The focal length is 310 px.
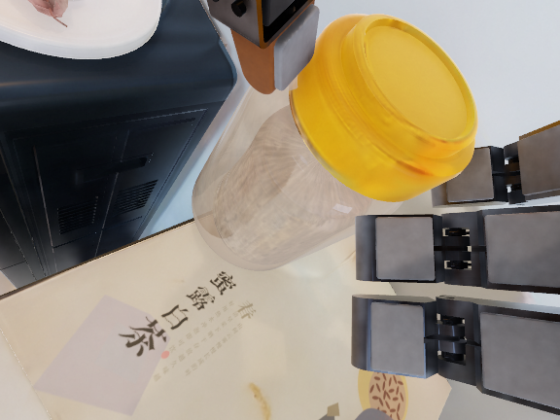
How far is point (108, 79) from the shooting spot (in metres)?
0.272

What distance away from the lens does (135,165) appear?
442 millimetres

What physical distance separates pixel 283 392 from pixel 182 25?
36.2 centimetres

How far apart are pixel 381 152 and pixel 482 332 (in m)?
0.075

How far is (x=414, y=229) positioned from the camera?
12.9 centimetres

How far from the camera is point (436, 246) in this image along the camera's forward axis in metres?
0.136

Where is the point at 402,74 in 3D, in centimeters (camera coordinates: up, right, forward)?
(5.6, 5.1, 12.9)

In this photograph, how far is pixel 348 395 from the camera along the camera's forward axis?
0.274 m

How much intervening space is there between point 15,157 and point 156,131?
13.2 centimetres

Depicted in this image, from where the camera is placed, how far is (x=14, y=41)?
230 millimetres

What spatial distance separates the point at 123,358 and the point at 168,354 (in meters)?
0.027

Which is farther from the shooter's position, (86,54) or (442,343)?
(86,54)

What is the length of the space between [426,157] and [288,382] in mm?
207

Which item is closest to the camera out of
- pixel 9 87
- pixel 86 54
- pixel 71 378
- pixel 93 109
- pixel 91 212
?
pixel 71 378

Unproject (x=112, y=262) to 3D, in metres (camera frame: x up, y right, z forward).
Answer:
(-0.034, -0.110, 0.212)

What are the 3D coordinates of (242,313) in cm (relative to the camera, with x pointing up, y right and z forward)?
(-8.1, -2.9, 24.8)

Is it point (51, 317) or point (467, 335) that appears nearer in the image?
point (467, 335)

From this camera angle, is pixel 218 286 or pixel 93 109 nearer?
pixel 218 286

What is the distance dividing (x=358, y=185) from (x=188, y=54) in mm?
275

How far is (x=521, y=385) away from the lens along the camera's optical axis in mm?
102

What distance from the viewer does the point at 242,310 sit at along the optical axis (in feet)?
0.816

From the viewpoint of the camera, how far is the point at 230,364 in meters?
0.230

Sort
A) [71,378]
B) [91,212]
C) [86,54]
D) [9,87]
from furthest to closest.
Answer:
1. [91,212]
2. [86,54]
3. [9,87]
4. [71,378]
